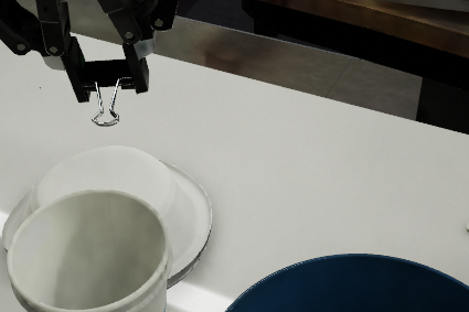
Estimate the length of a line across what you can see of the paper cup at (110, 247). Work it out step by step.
Physical size ~ 8.8 cm
Opposite edges: (11, 281), (167, 229)
Size in the image = sqrt((167 - 11)**2 + (281 - 229)**2) = 164 px
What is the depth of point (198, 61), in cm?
219.4
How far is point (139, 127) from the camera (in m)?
0.720
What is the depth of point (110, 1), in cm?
47.6
